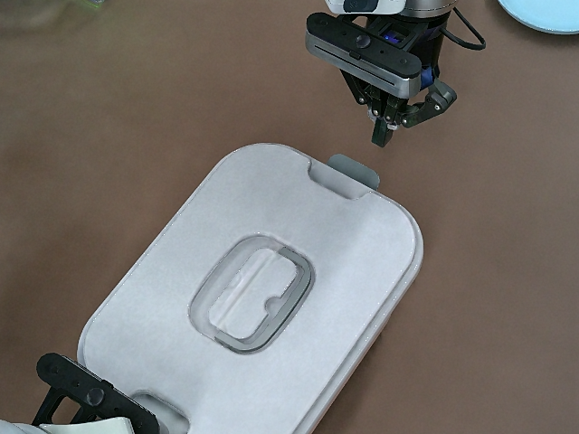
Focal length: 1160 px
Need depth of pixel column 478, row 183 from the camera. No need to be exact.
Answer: About 1.4 m
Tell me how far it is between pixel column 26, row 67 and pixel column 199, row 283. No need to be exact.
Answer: About 0.5 m
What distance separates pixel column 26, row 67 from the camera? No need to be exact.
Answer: About 1.5 m
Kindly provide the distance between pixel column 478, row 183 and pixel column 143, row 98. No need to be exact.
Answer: About 0.4 m
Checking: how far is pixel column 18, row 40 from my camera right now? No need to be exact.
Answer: About 1.5 m
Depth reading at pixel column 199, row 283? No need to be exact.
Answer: About 1.1 m
